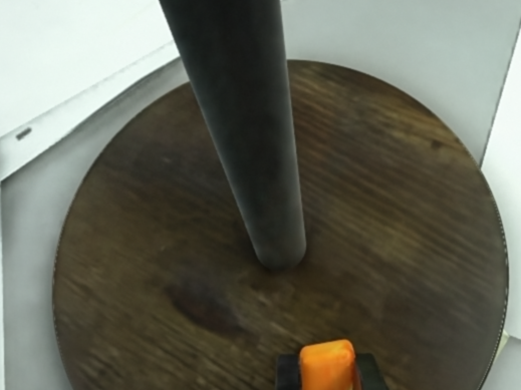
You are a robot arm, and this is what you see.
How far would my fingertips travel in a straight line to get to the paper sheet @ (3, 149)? About 17.3 centimetres.
